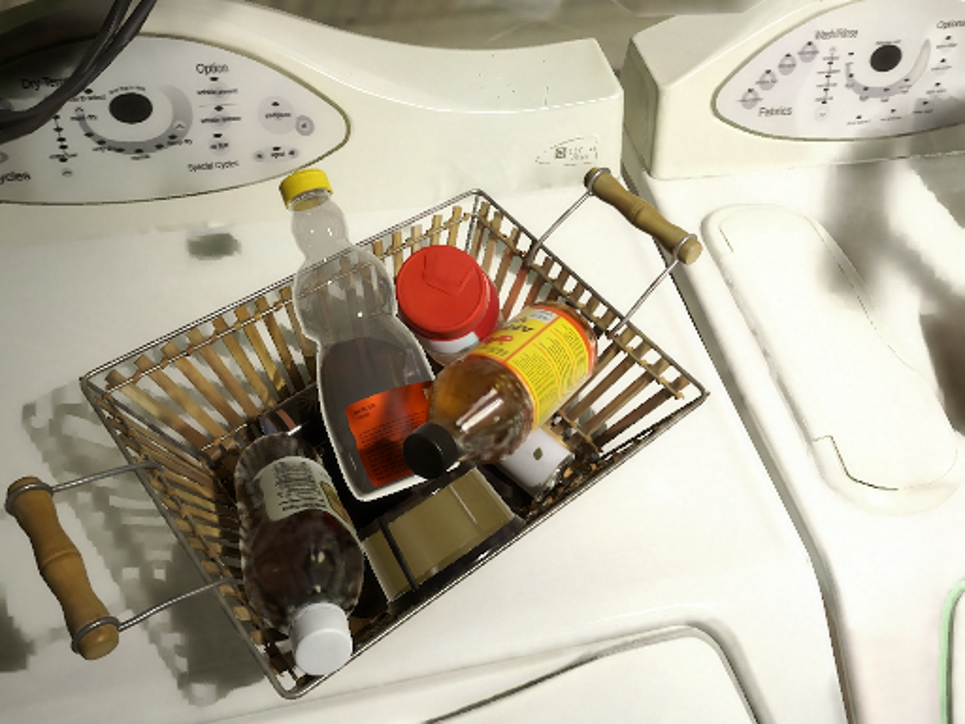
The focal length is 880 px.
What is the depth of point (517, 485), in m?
0.638
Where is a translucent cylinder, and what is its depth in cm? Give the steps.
Position in the image: (406, 572)
Opposite edges: (375, 574), (497, 495)
Apparent span = √((497 − 375)² + (574 − 495)²) = 145 px
Actual span ≈ 8.3 cm
Depth = focal length × actual span / apparent span = 880 × 8.3 / 145 = 50.4 cm
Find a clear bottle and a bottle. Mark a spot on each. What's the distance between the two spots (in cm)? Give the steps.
Clear bottle: pixel (374, 351), depth ≈ 57.9 cm
Bottle: pixel (492, 413), depth ≈ 53.0 cm
Gap across the image ≈ 8.6 cm
Depth gap = 57.9 − 53.0 = 4.9 cm
Total distance = √(gap across the image² + depth gap²) = √(8.6² + 4.9²) = 9.9 cm
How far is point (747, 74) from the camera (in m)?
0.839
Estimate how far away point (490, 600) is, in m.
0.591
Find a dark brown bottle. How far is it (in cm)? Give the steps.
Position in the image: (311, 551)
Opposite edges: (239, 546), (346, 513)
Apparent span = √((346 − 239)² + (546 − 513)²) = 112 px
Actual span ≈ 6.3 cm
Depth = focal length × actual span / apparent span = 880 × 6.3 / 112 = 49.5 cm
